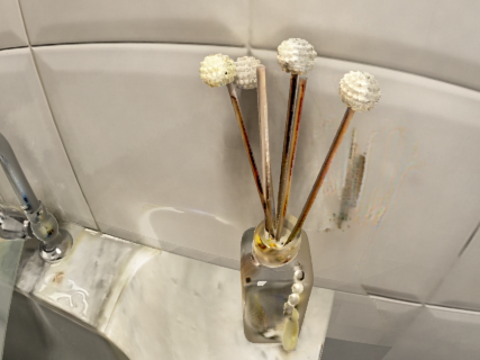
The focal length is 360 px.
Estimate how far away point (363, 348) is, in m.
0.479
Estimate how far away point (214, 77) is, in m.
0.196
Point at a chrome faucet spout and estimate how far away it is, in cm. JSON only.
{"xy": [46, 230], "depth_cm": 37.3}
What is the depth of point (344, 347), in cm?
48.8
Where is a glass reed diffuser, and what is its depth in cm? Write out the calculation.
Location: (269, 298)
Edge pixels: (240, 281), (313, 281)
Span in pixels = 313 - 240 = 73 px
Actual span ≈ 5.6 cm
Depth = focal length * actual span / span in pixels = 360 * 5.6 / 73 = 27.6 cm
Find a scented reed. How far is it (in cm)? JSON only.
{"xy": [292, 143], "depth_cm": 21.6}
